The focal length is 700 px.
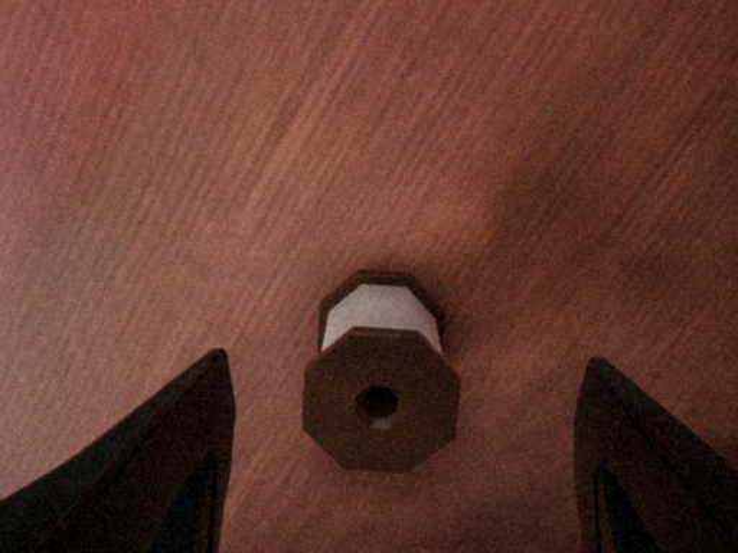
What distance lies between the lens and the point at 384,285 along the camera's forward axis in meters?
0.137

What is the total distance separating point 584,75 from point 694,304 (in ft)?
0.169

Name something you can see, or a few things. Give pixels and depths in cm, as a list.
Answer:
- bobbin [356,386]: 11.2 cm

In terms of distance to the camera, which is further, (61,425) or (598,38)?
(61,425)

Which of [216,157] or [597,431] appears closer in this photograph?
[597,431]

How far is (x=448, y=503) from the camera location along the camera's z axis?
0.518ft

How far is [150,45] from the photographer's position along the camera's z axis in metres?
0.127

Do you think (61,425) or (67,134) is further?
(61,425)

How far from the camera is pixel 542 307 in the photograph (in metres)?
0.142

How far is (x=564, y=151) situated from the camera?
0.132m

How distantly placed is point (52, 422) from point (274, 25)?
0.096 m

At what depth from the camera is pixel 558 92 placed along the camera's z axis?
0.423 ft

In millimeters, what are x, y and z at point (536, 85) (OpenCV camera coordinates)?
(31, -35, 129)

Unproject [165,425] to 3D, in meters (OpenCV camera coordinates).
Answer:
(-0.020, 0.015, 0.069)

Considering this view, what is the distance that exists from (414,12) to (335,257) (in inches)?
1.88

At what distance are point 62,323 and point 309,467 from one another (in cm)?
6.0

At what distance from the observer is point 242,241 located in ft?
0.456

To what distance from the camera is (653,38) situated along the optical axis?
0.412ft
